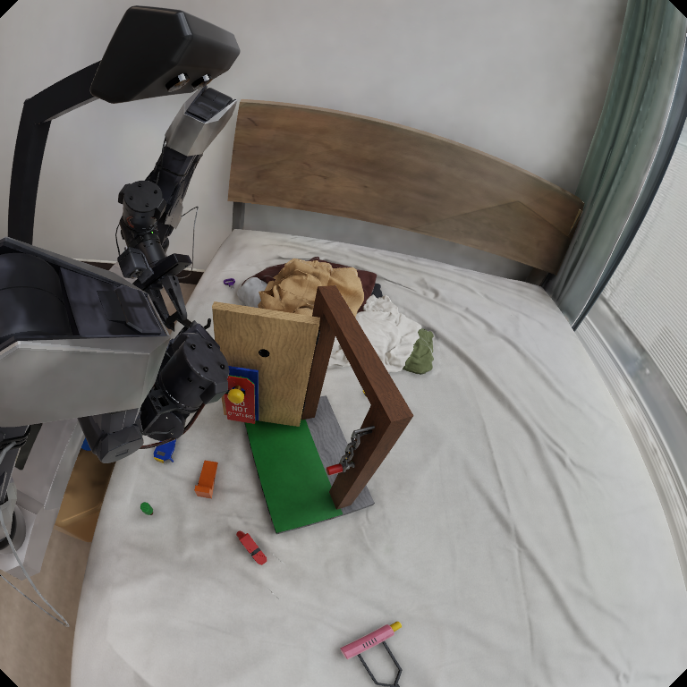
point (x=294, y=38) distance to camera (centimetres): 80
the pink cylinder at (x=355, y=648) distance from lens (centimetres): 33
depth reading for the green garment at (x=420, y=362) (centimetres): 80
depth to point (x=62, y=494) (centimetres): 33
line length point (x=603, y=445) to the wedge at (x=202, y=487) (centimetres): 105
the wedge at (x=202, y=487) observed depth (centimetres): 47
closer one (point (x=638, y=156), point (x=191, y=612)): point (x=191, y=612)
